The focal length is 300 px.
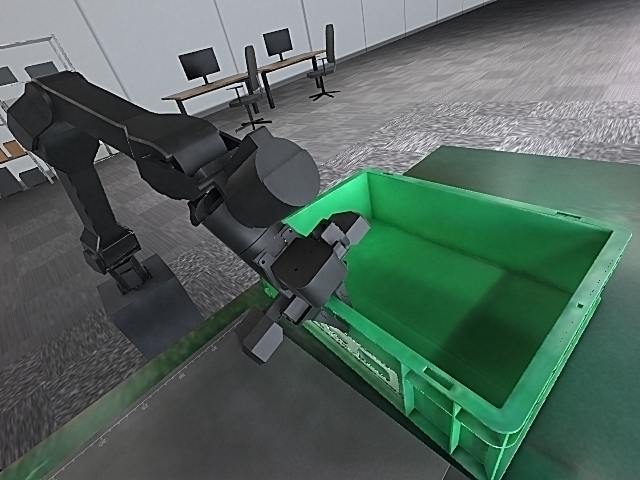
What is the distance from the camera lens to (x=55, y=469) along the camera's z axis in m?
0.333

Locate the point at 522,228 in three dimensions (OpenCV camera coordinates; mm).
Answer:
(278, -16, 414)

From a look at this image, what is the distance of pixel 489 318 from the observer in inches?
15.86

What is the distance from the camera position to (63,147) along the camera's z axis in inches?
15.30

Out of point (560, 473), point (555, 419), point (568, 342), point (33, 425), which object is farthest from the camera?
point (33, 425)

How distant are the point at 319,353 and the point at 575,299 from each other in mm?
294

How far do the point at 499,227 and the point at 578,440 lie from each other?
0.849ft

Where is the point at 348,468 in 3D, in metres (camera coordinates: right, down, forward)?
(0.026, 0.210, 0.277)

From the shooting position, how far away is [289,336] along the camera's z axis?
454 millimetres

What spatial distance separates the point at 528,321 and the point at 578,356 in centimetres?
5.8

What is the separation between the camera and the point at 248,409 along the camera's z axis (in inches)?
13.44

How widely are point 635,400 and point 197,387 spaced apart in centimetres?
47.6

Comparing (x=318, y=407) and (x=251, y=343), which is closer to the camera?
(x=251, y=343)

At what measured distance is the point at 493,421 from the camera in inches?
8.45

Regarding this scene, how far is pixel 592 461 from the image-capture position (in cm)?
27.3

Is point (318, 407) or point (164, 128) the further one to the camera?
point (318, 407)

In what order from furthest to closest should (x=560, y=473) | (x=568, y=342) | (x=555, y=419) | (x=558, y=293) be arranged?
(x=558, y=293) > (x=555, y=419) > (x=560, y=473) > (x=568, y=342)

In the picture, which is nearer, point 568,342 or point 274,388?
point 568,342

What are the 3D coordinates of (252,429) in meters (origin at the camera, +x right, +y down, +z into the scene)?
(-0.072, 0.203, 0.323)

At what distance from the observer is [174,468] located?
308 mm

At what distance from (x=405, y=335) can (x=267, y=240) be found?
24.2 cm

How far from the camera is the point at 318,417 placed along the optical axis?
319 mm

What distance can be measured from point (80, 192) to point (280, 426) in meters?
0.439
